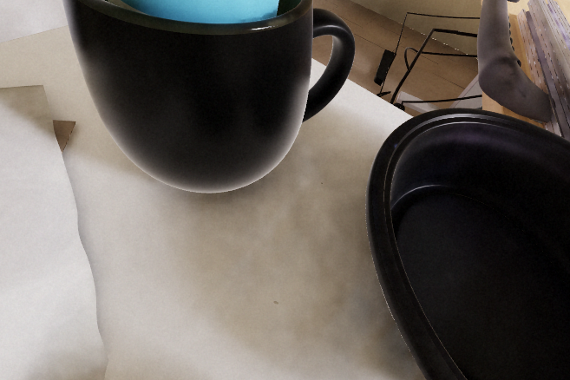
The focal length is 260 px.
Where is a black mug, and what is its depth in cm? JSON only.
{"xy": [239, 129], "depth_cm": 9.9}
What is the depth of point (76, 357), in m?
0.106
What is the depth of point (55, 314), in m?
0.109
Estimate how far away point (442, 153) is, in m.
0.176
